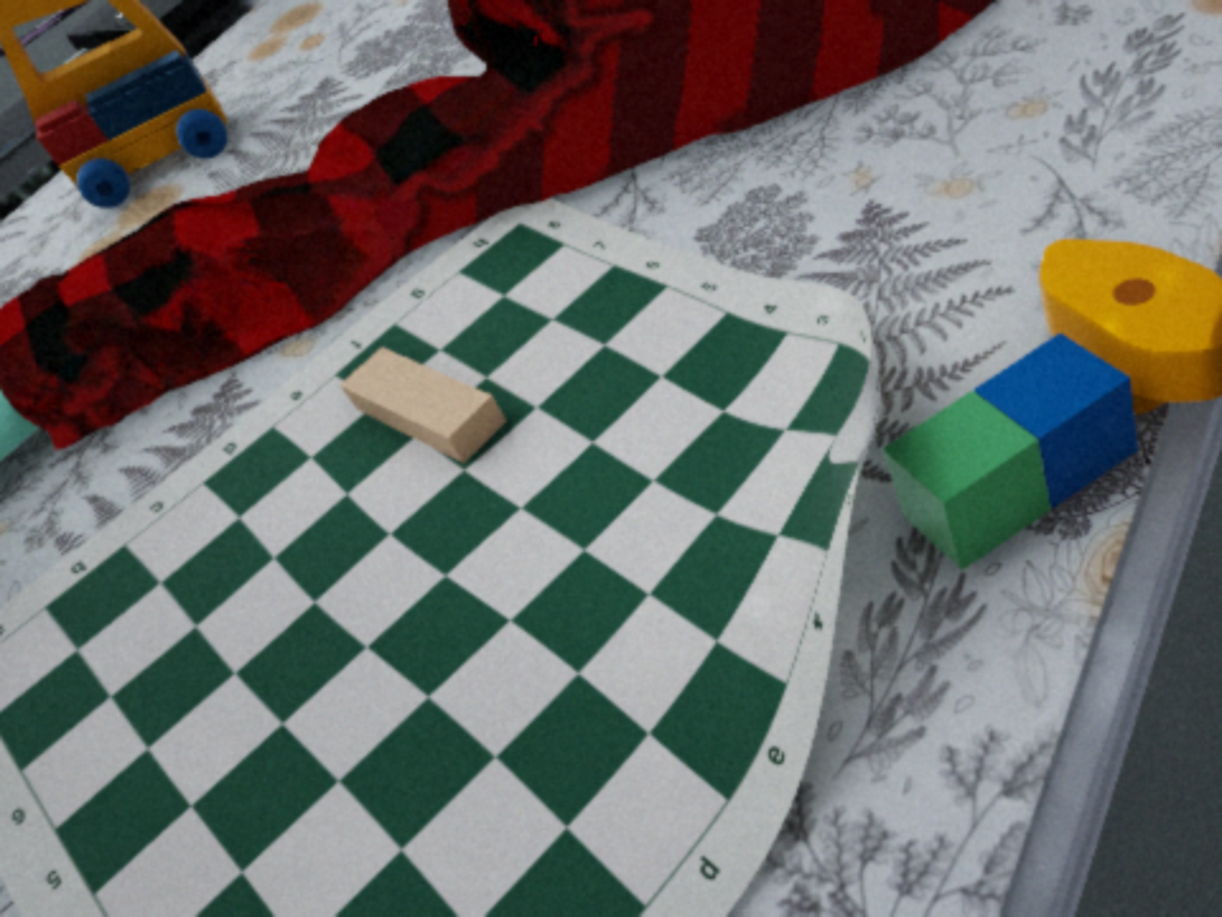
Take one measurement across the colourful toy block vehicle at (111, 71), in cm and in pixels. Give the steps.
Physical size ≈ 9.2 cm
Opposite edges: (30, 113), (175, 39)
Apparent size = √((175 - 30)² + (113 - 39)²) = 163 px
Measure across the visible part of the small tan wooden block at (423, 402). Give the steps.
Physical size ≈ 2.8 cm
Opposite edges: (407, 435), (438, 372)
Apparent size = √((438 - 407)² + (435 - 372)²) = 70 px
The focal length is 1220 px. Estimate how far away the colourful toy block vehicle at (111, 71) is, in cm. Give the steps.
Distance from the camera = focal length × physical size / apparent size = 1220 × 9.2 / 163 = 68.9 cm
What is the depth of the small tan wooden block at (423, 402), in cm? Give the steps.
Distance from the camera = focal length × physical size / apparent size = 1220 × 2.8 / 70 = 48.8 cm
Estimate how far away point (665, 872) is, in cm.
33.3
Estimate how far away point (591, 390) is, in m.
0.481
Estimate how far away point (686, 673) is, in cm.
37.5
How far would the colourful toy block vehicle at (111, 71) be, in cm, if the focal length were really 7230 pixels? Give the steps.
Distance from the camera = focal length × physical size / apparent size = 7230 × 9.2 / 163 = 408.1 cm
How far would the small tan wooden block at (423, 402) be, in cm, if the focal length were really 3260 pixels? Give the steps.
Distance from the camera = focal length × physical size / apparent size = 3260 × 2.8 / 70 = 130.4 cm
